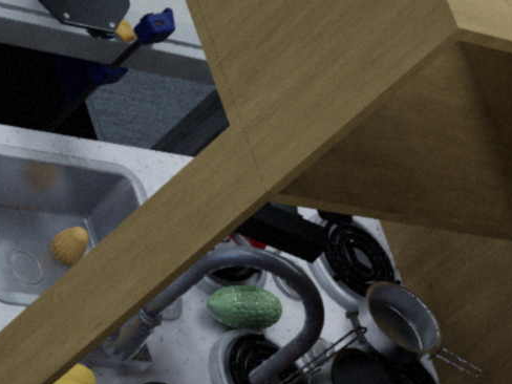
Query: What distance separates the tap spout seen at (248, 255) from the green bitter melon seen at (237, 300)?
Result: roughly 0.22 metres
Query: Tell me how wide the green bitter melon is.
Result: Something like 0.04 metres.
